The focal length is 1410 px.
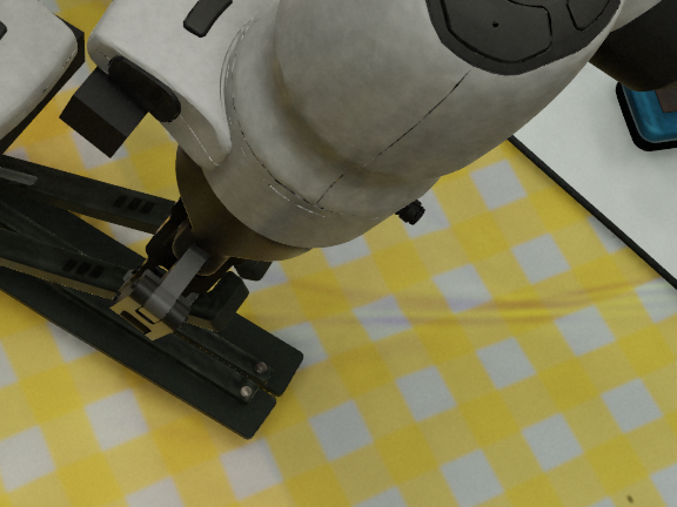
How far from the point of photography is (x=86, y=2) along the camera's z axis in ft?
2.894

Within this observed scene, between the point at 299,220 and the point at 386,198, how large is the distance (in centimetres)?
3.6

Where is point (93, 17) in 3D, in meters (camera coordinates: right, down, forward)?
(-0.153, -0.148, 0.878)

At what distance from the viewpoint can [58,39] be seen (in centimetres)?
63.7

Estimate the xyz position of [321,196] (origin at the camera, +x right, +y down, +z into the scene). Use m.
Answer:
(-0.006, -0.020, 0.485)

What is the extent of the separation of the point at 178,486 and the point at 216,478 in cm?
2.1

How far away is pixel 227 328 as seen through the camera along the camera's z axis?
792 mm

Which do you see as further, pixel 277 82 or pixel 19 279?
pixel 19 279

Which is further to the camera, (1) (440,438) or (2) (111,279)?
(1) (440,438)

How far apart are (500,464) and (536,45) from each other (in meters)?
0.432

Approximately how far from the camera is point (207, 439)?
77.0cm

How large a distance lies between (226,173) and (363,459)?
30.7 cm

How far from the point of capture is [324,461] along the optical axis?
773 mm

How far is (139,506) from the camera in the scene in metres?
0.749

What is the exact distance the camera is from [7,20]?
2.066ft

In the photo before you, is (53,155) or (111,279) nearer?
(111,279)

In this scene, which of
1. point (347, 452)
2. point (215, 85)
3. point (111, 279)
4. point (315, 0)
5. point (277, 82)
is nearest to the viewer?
point (315, 0)

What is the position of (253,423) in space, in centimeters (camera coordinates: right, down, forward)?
(-4.7, 9.3, 77.0)

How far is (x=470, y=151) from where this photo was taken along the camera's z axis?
1.442 feet

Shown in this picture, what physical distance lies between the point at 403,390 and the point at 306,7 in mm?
402

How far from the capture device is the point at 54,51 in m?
0.635

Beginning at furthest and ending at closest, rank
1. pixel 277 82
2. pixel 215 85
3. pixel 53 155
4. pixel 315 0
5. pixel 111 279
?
pixel 53 155
pixel 111 279
pixel 215 85
pixel 277 82
pixel 315 0
